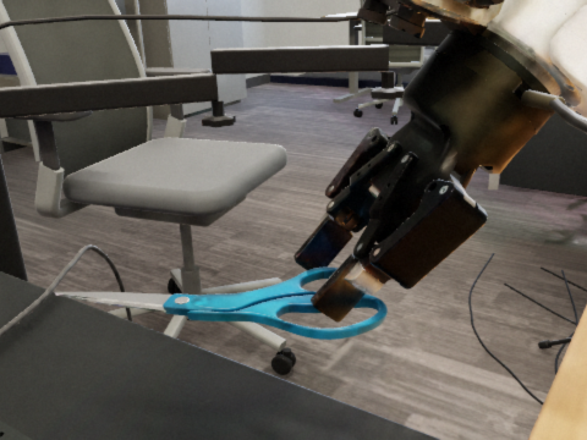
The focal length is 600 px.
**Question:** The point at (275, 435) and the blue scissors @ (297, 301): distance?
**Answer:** 4.3 inches

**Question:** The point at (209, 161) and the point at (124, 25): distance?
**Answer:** 21.2 inches

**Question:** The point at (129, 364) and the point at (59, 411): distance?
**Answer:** 2.6 inches

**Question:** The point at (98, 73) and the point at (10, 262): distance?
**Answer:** 45.8 inches

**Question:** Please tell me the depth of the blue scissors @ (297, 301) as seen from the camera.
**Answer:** 14.1 inches

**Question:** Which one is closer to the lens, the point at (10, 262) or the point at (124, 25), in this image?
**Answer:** The point at (10, 262)

